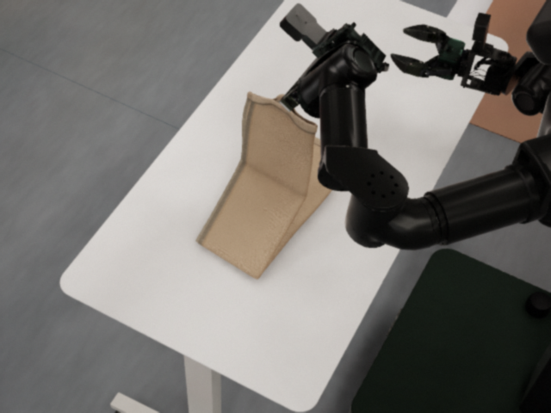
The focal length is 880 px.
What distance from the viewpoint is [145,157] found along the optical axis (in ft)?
10.079

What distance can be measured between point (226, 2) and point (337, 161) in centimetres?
243.8

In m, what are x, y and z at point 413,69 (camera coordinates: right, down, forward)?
(0.302, -0.300, 1.936)

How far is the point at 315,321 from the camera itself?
5.927ft

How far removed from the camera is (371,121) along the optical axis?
214.0 cm

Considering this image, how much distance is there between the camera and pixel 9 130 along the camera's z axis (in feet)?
10.271

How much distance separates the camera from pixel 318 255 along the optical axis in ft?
6.241

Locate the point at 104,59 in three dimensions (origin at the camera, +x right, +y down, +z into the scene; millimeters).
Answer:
(-648, -556, 3353)

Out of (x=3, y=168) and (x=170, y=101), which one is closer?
(x=3, y=168)

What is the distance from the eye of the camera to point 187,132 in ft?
6.870

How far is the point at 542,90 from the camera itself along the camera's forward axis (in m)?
1.879

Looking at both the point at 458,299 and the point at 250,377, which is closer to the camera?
the point at 250,377

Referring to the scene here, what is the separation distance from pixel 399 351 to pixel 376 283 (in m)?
0.486

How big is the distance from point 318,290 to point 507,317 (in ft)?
2.452

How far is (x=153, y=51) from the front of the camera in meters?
3.388

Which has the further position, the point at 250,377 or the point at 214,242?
the point at 214,242

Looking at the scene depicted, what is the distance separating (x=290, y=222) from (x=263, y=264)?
10.5 centimetres
